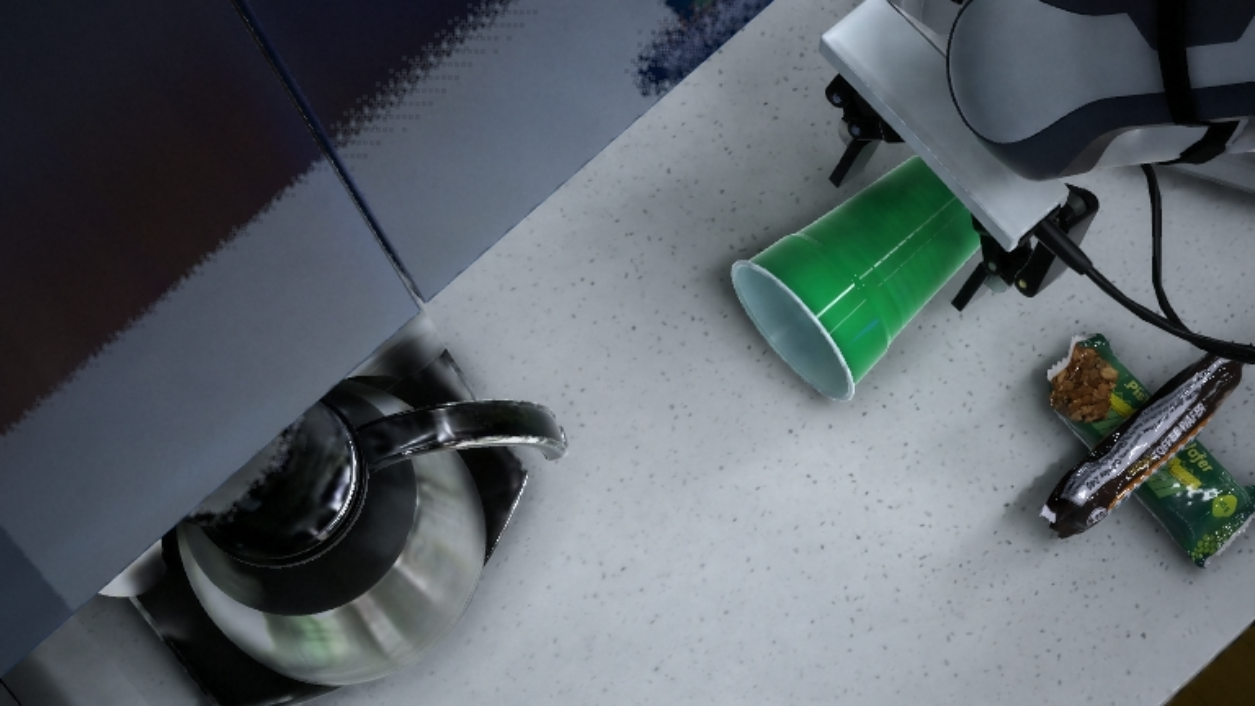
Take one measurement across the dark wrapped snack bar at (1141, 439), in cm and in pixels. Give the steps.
Actual size: about 3.0 cm
Endpoints: (1124, 420), (1164, 465)
Apparent size = sqrt((1164 - 1124)^2 + (465 - 420)^2) = 60 px
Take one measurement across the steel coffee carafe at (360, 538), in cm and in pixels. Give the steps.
Actual size: about 19.1 cm
Endpoints: (238, 646), (518, 400)
Apparent size = sqrt((518 - 238)^2 + (646 - 400)^2) = 373 px
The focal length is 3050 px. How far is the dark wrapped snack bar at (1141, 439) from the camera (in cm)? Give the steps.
Distance = focal length * actual size / apparent size = 3050 * 3.0 / 60 = 152.5 cm
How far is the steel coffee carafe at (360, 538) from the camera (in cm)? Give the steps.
Distance = focal length * actual size / apparent size = 3050 * 19.1 / 373 = 156.2 cm
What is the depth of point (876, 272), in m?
1.558
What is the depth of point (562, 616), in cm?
160.6
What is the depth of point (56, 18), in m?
0.683
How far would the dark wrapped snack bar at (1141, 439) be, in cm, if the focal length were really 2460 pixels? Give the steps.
Distance = focal length * actual size / apparent size = 2460 * 3.0 / 60 = 123.0 cm
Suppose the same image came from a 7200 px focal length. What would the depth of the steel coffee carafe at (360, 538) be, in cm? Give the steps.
Distance = focal length * actual size / apparent size = 7200 * 19.1 / 373 = 368.7 cm
